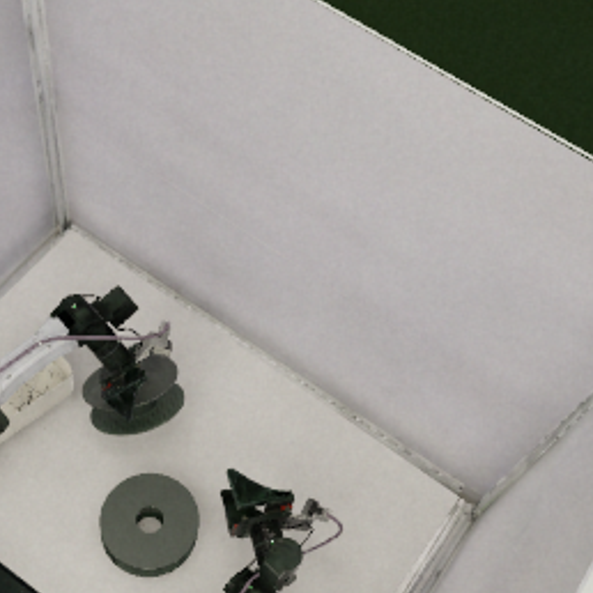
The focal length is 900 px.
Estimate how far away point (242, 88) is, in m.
1.51
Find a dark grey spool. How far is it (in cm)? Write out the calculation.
Position in the image: (175, 516)
Edges: (149, 473), (149, 576)
Span in pixels = 576 - 473 = 103 px
Actual span ≈ 20.9 cm
Distance = focal length · actual span / span in pixels = 900 · 20.9 / 103 = 182.6 cm
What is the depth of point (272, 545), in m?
1.48
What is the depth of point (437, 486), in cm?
198.9
